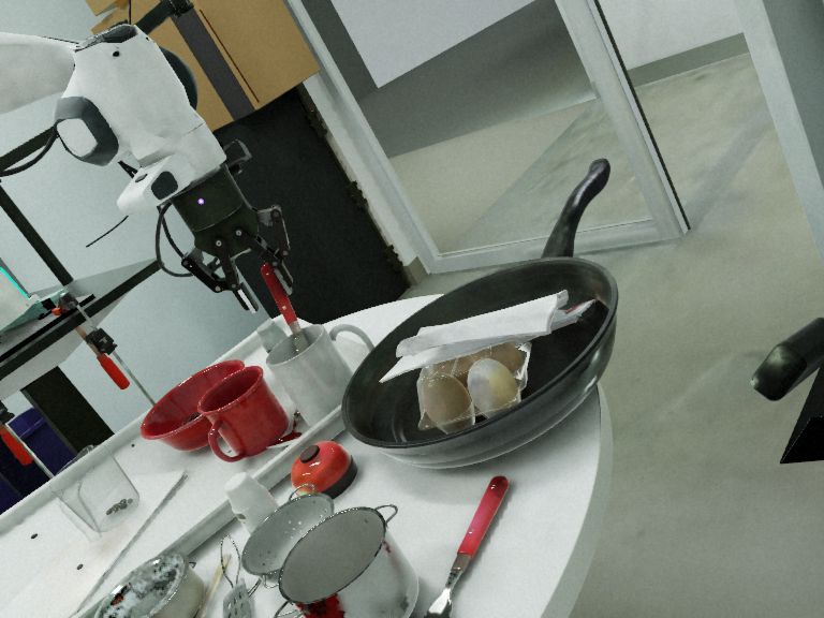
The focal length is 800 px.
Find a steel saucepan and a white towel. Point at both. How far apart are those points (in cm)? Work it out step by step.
Steel saucepan: pixel (376, 569), depth ~ 58.2 cm
White towel: pixel (485, 326), depth ~ 71.8 cm
Offset in the image plane ~ 19.7 cm
Depth offset = 71.8 - 58.2 = 13.6 cm
Straight-line distance = sqrt(offset in the image plane**2 + depth offset**2) = sqrt(19.7**2 + 13.6**2) = 23.9 cm
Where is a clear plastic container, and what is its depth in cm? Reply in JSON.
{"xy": [103, 482], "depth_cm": 95.6}
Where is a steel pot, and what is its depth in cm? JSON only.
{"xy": [189, 602], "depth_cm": 74.8}
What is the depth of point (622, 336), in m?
2.207
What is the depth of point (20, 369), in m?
1.393
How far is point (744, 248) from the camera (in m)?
2.284
